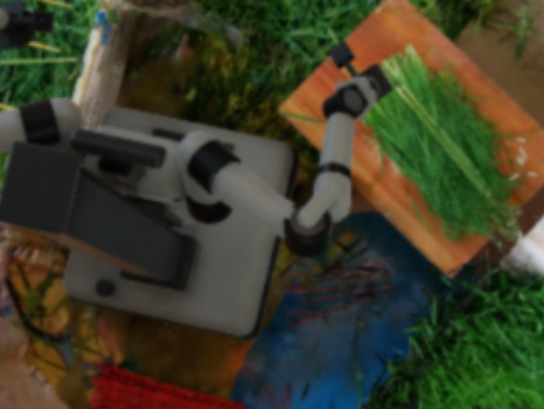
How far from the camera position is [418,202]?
2760mm

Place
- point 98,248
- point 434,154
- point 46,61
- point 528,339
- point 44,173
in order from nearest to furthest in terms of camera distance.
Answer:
point 44,173 < point 98,248 < point 528,339 < point 434,154 < point 46,61

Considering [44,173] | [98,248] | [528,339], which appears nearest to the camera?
[44,173]

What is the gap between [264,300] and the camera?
116.27 inches

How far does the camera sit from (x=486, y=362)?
2548 mm

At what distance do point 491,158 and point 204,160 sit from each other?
0.76 metres

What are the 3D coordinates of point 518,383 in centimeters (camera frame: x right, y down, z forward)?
(51.9, 37.6, 253.9)

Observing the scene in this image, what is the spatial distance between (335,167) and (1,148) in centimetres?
63.7

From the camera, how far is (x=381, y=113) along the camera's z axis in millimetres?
2752

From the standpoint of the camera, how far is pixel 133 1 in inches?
121.58

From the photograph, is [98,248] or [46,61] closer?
[98,248]

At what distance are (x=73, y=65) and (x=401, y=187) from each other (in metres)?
0.85

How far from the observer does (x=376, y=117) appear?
275.9 cm

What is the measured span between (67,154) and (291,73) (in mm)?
1299

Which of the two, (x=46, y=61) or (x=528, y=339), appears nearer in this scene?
(x=528, y=339)

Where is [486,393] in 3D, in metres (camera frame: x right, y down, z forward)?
(0.455, 0.400, 2.554)

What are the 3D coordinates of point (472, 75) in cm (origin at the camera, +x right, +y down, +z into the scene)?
(45.3, -29.0, 277.7)

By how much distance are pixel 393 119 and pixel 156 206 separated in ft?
1.93

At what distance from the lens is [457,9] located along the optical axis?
3.01 m

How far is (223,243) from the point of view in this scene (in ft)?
9.47

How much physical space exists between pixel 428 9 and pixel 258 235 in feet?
2.21

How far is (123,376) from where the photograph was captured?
301.7 centimetres

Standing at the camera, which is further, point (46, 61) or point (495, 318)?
point (46, 61)
